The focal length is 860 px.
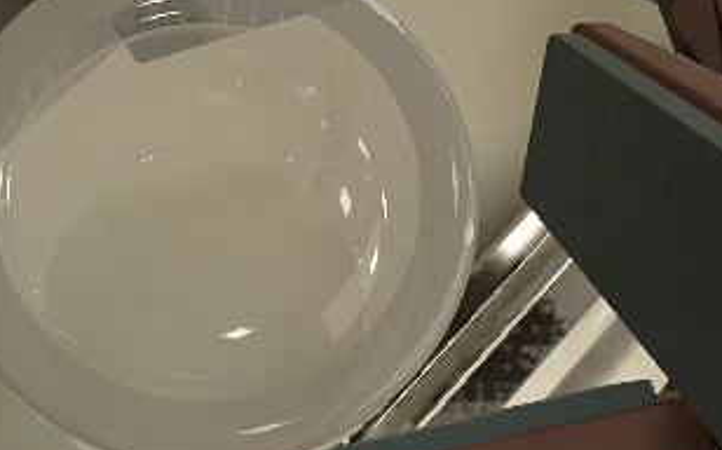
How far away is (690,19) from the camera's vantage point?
13.9cm

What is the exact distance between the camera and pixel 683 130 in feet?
0.243

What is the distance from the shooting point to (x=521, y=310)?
31.0cm

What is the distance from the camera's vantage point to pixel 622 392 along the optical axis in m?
0.116

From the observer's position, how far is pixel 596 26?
99 mm

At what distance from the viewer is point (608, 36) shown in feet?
0.312

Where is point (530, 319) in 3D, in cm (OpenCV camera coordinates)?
(5.7, 3.3, 31.0)

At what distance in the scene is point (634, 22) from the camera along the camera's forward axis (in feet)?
1.152

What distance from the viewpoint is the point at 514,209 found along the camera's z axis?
0.322 metres

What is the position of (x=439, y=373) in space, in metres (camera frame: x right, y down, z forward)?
(0.025, 0.050, 0.291)

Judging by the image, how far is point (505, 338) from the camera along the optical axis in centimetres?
30.6
